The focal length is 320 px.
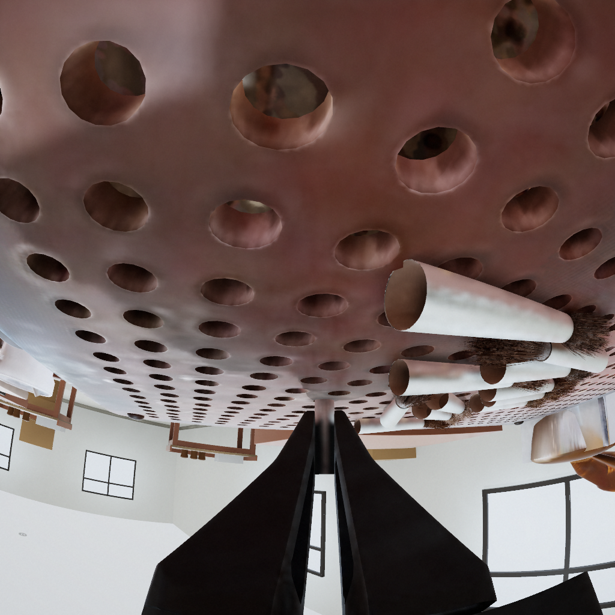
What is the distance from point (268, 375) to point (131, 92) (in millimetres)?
89

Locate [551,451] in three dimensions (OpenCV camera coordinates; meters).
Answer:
(0.253, 0.149, 0.240)

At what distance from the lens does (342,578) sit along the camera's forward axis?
0.068 metres

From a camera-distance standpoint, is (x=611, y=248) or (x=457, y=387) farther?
(x=457, y=387)

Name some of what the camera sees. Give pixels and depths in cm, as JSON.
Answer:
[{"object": "white tube", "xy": [460, 304], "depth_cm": 3.4}]

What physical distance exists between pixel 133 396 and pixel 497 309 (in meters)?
0.133

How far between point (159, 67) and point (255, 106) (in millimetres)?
69

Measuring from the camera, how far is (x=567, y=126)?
0.018m

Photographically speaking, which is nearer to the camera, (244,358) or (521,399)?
(244,358)

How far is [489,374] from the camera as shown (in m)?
0.071

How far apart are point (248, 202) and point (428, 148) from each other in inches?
2.46

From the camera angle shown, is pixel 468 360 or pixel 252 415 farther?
pixel 252 415

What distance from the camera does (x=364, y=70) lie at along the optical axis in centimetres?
1.7

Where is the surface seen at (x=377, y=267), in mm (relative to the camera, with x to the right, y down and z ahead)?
(9, -5, 38)

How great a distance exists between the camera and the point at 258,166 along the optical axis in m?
0.025

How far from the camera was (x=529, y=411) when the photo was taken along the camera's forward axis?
206 mm

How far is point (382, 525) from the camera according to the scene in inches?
1.80

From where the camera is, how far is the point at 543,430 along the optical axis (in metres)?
0.262
